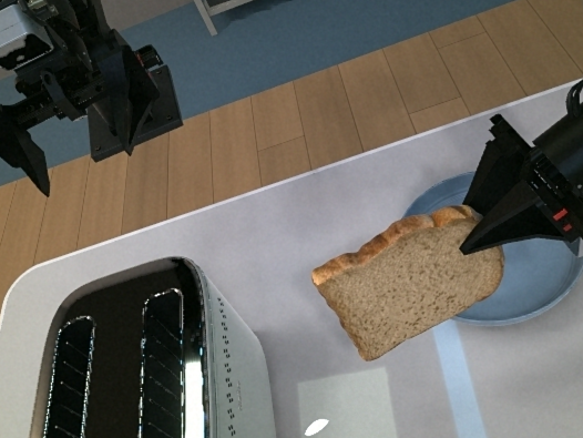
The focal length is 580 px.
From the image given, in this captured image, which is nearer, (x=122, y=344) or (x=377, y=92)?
(x=122, y=344)

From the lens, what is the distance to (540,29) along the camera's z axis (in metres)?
1.989

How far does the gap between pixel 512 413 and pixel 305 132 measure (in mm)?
1583

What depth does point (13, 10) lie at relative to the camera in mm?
408

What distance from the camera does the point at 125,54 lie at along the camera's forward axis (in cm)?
45.9

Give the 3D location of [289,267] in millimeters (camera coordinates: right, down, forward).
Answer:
(-2, 65, 766)

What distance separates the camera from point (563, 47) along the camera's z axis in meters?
1.902

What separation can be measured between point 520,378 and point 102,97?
1.597 feet

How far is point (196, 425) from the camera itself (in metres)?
0.468

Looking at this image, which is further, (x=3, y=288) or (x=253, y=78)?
(x=253, y=78)

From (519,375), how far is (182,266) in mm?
361

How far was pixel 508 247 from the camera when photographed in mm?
673

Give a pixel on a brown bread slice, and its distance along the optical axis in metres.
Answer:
(392, 308), 0.499 metres

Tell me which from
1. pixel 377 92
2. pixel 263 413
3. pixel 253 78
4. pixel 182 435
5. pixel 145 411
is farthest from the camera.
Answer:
pixel 253 78

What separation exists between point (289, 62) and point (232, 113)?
1.073ft

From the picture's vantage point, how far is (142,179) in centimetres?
220.1

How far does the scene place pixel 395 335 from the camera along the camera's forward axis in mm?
520

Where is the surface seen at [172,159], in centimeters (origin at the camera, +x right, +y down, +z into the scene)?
(-45.8, -23.0, 221.5)
